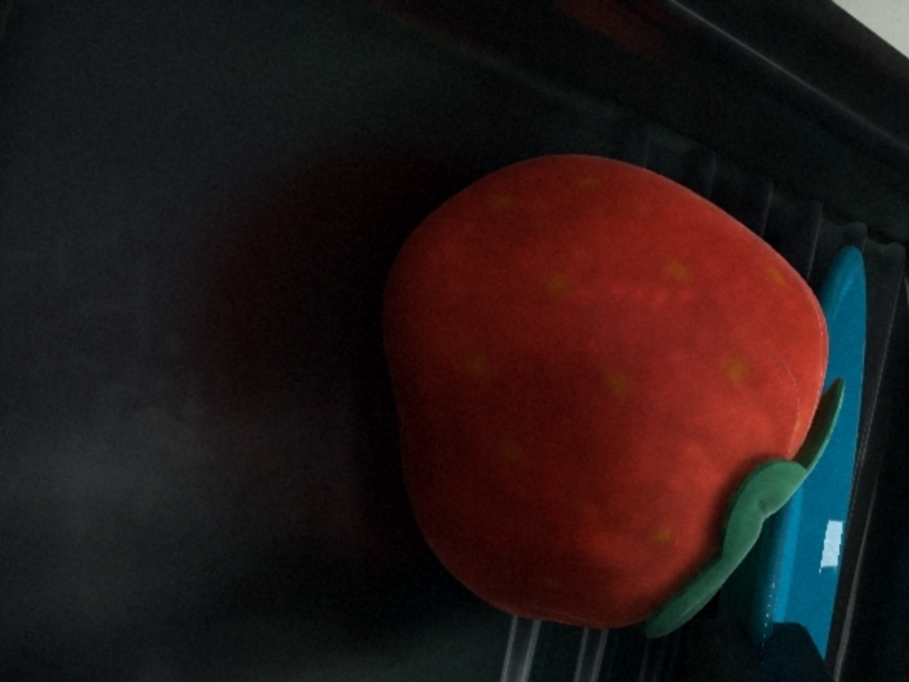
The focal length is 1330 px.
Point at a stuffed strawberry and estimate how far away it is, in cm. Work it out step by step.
Pixel: (565, 492)
Edges: (401, 247), (761, 528)
Apparent span = √((761 - 401)² + (528 - 247)²) = 457 px
Real span ≈ 4.9 cm
Depth = focal length · real span / apparent span = 1330 · 4.9 / 457 = 14.3 cm
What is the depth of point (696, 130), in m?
0.188
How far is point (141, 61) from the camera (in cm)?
12.8
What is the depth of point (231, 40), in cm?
13.5
